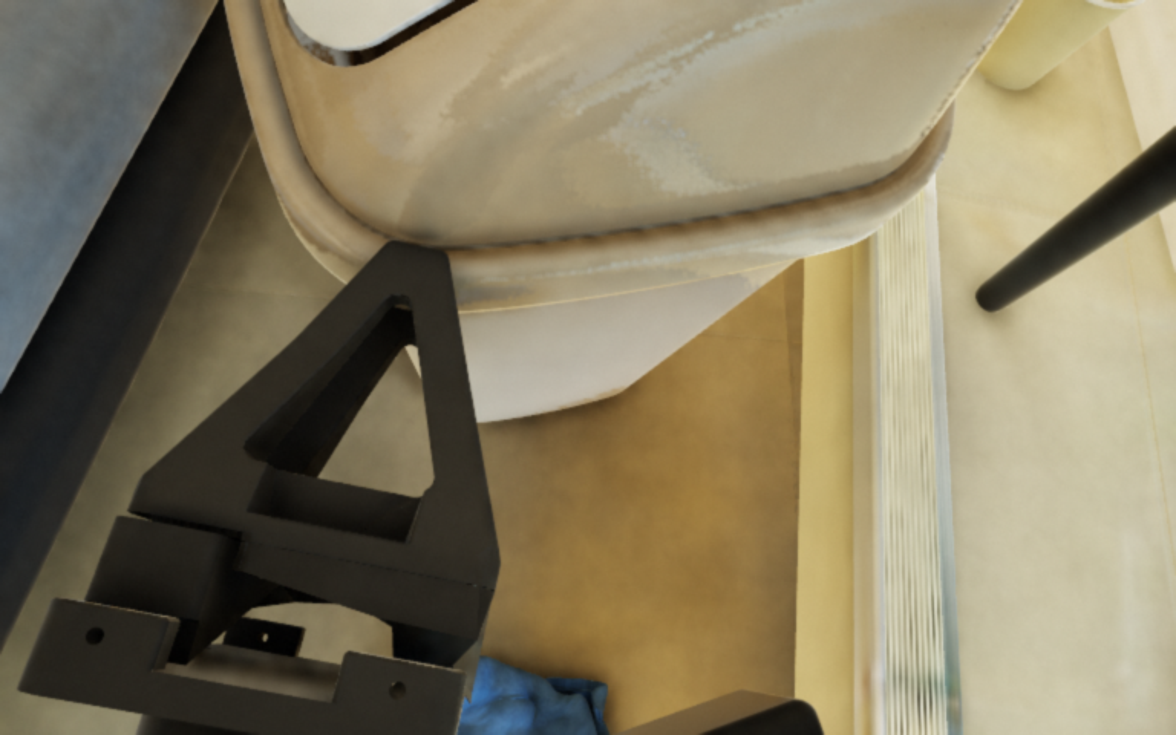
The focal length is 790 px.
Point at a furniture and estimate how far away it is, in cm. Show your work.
Location: (1144, 181)
Edge pixels: (1072, 209), (1102, 246)
Size in the image = √((1102 - 1072)² + (246 - 209)²) = 48 px
True size ≈ 2.1 cm
Distance from the camera = focal length × true size / size in the image = 790 × 2.1 / 48 = 34.6 cm
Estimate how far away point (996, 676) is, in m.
0.36
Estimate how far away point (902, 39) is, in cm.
16.1
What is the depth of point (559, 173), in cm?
17.0
